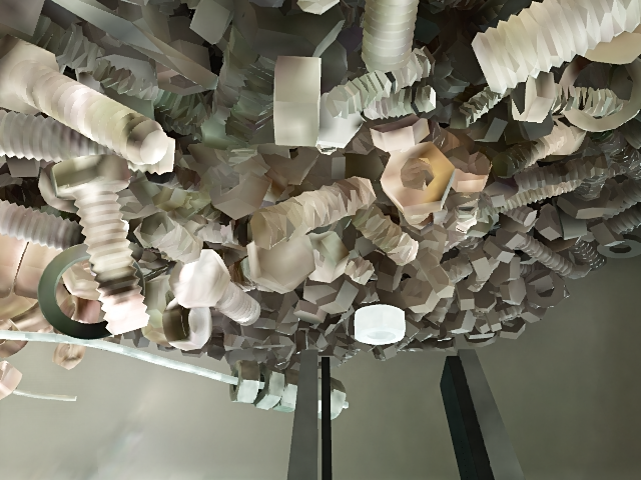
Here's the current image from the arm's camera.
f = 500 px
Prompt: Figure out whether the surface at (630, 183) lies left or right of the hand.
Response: right

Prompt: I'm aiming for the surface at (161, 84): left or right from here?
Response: left

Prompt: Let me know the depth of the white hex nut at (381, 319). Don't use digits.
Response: one hundred thirty millimetres

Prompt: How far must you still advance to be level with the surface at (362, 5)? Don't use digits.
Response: twenty-four millimetres

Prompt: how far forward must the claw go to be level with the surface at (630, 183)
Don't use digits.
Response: forty-eight millimetres

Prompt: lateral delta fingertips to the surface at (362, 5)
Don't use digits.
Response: left by nine millimetres

